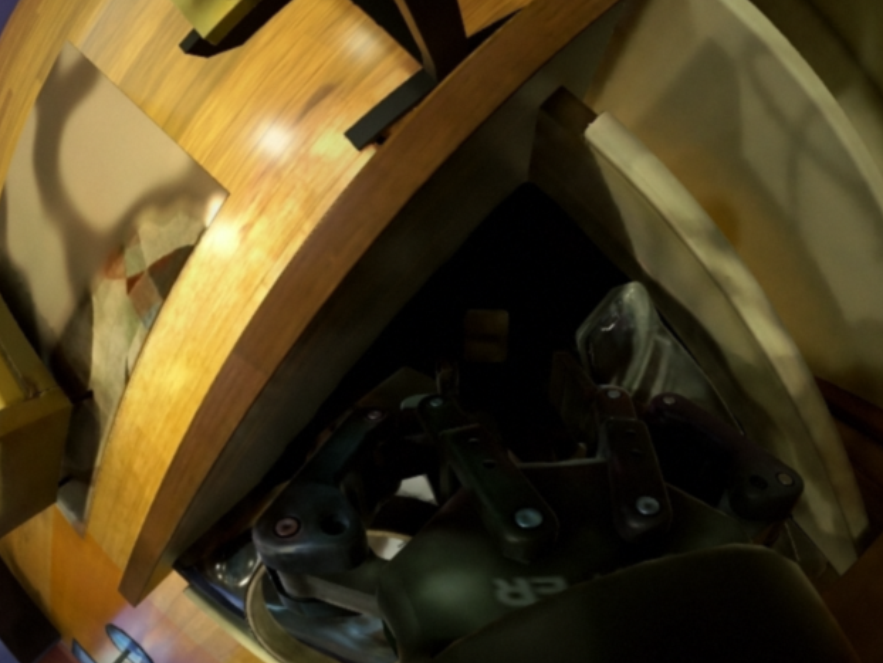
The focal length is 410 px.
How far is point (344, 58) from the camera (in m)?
0.891
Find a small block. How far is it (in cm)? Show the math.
Pixel: (489, 332)
Endpoints: (486, 309), (486, 361)
Size in the image = 361 − 309 = 52 px
True size ≈ 2.6 cm
Distance from the camera = focal length × true size / size in the image = 410 × 2.6 / 52 = 20.5 cm
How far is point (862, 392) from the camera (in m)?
0.163
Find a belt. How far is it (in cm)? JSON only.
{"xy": [280, 648], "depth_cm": 14.5}
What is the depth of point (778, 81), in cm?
8.2
